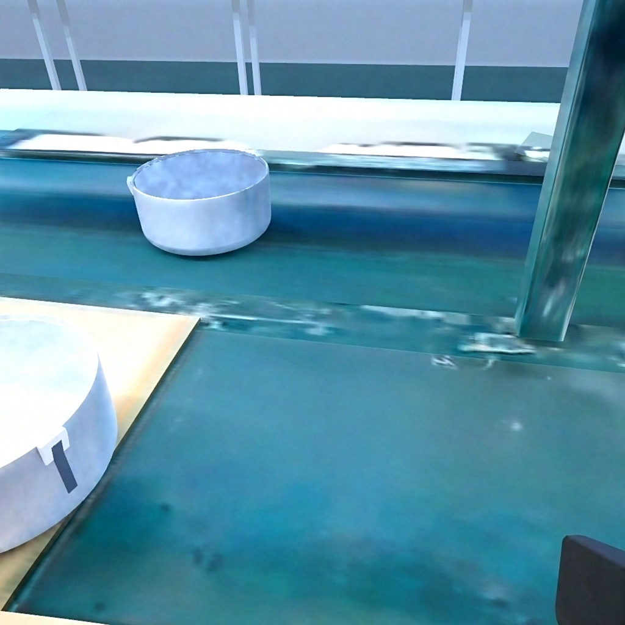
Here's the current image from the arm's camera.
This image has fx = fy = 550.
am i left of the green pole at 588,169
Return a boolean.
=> true
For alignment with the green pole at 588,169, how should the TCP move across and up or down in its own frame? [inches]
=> 8.6 in to the right, then 2.9 in up
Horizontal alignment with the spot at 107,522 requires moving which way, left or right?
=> left
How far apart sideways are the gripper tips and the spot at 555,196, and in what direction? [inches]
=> 7.9 in to the right
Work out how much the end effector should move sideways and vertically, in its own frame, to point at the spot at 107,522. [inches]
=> 5.2 in to the left, then 6.5 in down
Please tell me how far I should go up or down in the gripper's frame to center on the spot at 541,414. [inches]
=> 4.7 in down
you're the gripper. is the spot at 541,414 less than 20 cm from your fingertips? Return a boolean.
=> false
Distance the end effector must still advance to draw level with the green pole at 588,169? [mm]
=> 366 mm
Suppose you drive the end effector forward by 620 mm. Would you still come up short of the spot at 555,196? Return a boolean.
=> false
